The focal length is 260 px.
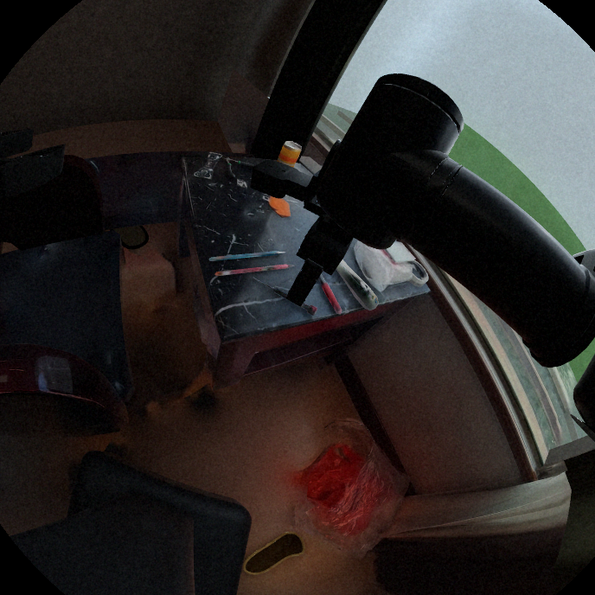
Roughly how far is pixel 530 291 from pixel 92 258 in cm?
84.9

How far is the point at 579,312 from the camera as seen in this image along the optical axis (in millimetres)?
94

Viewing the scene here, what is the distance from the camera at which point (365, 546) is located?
22.10 inches

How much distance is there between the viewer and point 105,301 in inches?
20.65

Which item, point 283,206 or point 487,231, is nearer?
point 487,231

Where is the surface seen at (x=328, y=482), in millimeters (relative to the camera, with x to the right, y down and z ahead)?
(94, 606, 708)

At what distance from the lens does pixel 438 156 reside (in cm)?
13.6

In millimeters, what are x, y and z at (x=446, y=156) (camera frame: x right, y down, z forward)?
(100, -97, 140)

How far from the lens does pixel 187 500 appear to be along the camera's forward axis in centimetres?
45.9

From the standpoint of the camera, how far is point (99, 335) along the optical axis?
477 mm

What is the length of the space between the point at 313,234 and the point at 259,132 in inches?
54.35

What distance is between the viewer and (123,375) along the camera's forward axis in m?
0.463

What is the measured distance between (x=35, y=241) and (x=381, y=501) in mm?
1320

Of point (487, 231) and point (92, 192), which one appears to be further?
point (92, 192)

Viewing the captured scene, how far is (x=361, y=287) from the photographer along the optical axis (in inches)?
19.87

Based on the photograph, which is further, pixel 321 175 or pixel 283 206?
pixel 283 206
